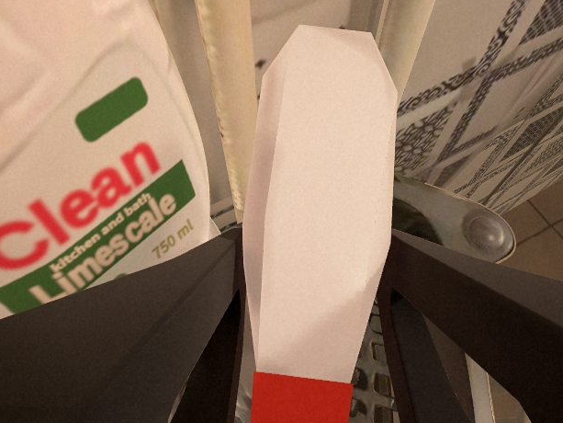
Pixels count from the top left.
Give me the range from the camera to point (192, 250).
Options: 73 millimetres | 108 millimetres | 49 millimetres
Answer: 73 millimetres
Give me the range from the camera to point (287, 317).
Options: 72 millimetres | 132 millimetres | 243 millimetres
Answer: 72 millimetres
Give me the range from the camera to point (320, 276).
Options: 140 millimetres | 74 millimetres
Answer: 74 millimetres
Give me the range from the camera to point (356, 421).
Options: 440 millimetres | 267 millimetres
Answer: 267 millimetres
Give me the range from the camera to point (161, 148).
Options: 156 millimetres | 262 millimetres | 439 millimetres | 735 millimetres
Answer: 156 millimetres
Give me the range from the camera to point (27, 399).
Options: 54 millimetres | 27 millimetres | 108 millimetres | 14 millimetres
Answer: 27 millimetres
